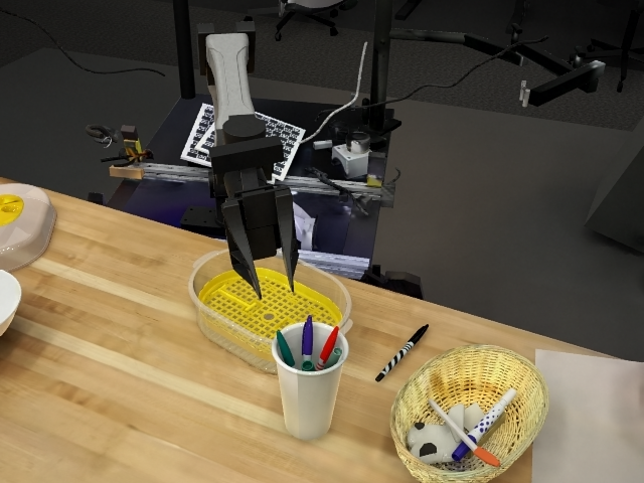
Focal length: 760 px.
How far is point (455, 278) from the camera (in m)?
2.780
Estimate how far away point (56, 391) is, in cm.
101.8
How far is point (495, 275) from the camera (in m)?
2.800
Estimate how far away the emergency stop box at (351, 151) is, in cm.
173.0
